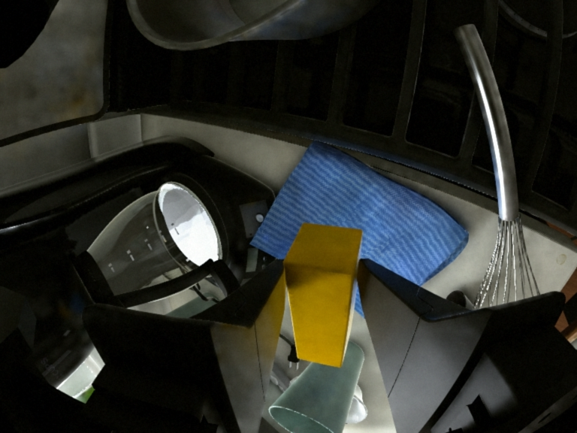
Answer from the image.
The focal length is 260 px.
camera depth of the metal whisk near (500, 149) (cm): 11.5
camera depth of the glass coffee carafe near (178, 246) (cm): 24.9
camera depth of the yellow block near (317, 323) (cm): 11.2
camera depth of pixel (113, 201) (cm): 28.8
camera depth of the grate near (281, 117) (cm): 20.2
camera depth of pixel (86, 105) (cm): 19.0
